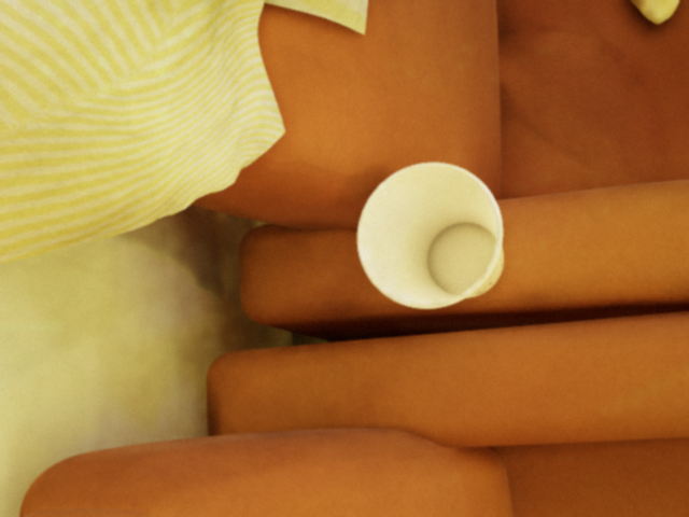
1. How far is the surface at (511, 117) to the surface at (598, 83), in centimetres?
That's roughly 8 centimeters.
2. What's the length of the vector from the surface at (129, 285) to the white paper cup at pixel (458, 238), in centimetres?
Roughly 24 centimeters in a straight line.
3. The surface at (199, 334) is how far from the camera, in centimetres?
Roughly 73 centimeters.
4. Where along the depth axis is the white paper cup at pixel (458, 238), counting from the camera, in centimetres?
Its depth is about 58 centimeters.
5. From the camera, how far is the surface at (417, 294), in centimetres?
About 52 centimeters from the camera.
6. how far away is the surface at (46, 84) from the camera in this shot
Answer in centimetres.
35 centimeters from the camera.
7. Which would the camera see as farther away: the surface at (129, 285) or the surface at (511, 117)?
Looks like the surface at (511, 117).
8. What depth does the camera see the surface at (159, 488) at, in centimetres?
Around 39 centimeters.
